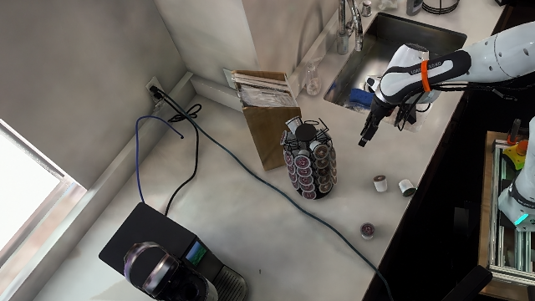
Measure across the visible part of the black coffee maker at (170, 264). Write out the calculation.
True span ≈ 35.5 cm
Edge pixels: (117, 229), (218, 296)
Span in the image = √((218 − 117)² + (296 − 229)²) = 121 px
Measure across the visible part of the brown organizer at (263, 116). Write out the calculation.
True span ≈ 18.4 cm
Edge pixels: (246, 122), (297, 105)
Span in the image = √((297 − 246)² + (122 − 105)²) = 54 px
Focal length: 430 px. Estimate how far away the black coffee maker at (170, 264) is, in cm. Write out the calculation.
Distance = focal length × true span ÷ span in the image = 430 × 35.5 ÷ 121 = 126.2 cm
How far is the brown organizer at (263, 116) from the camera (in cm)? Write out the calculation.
Distance = focal length × true span ÷ span in the image = 430 × 18.4 ÷ 54 = 146.5 cm
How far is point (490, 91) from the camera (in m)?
2.688
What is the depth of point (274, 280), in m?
1.458
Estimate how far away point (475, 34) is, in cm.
184.7
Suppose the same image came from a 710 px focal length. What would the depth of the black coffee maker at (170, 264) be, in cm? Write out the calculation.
Distance = focal length × true span ÷ span in the image = 710 × 35.5 ÷ 121 = 208.3 cm
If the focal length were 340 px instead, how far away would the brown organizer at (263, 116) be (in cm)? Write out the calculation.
Distance = focal length × true span ÷ span in the image = 340 × 18.4 ÷ 54 = 115.9 cm
